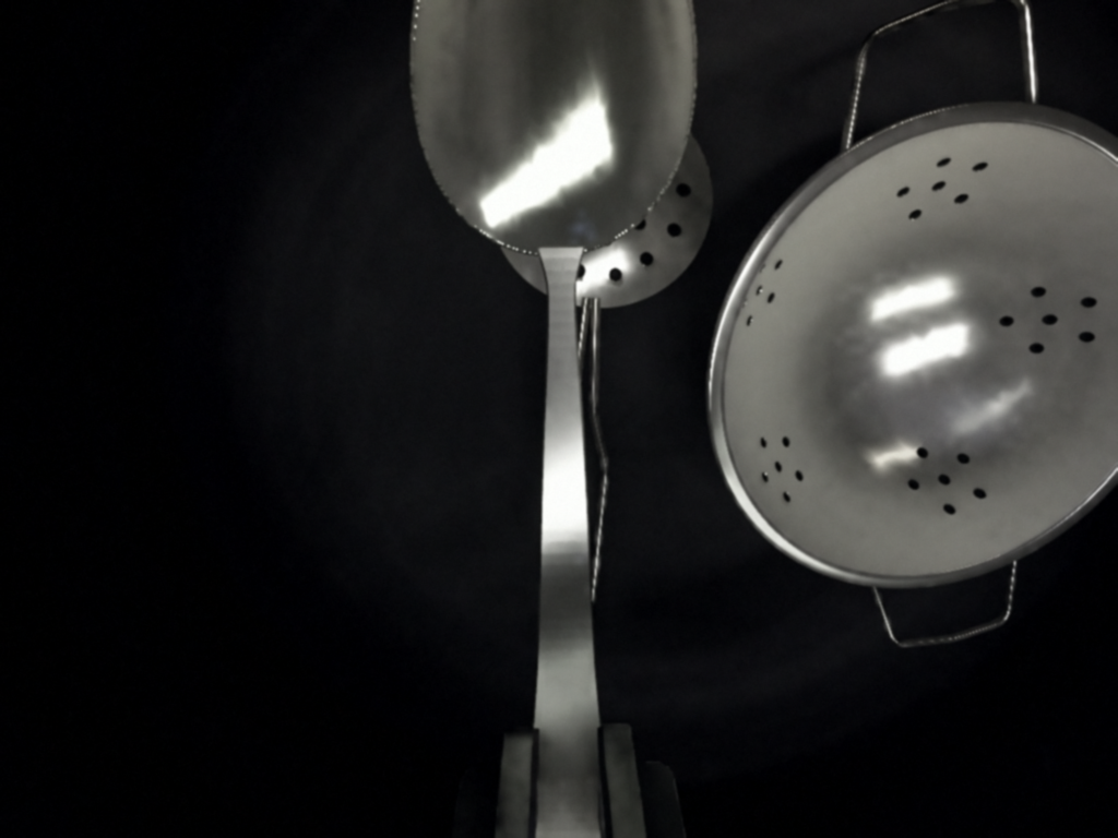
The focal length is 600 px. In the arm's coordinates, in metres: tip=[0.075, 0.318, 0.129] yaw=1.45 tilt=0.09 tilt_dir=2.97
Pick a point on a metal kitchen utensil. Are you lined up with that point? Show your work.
Metal kitchen utensil: at (888, 379)
Where the gripper would land: (564, 554)
Error right in the image ≈ 0.085 m
Error up in the image ≈ 0.056 m
Image right, in the arm's axes = (cos(yaw), sin(yaw)) = (cos(1.45), sin(1.45)) = (0.121, 0.993)
Image up, in the arm's axes = (-sin(yaw), cos(yaw)) = (-0.993, 0.121)
Move = error right × image right + error up × image up = 0.085 × (0.121, 0.993) + 0.056 × (-0.993, 0.121) = (-0.045, 0.091) m
Target = tip + move = (0.075, 0.318) + (-0.045, 0.091) = (0.030, 0.409) m
Length of the move = √((-0.045)² + 0.091²) = 0.102 m
Lined up (within 0.02 m)? 0.102 ≥ 0.02, so no
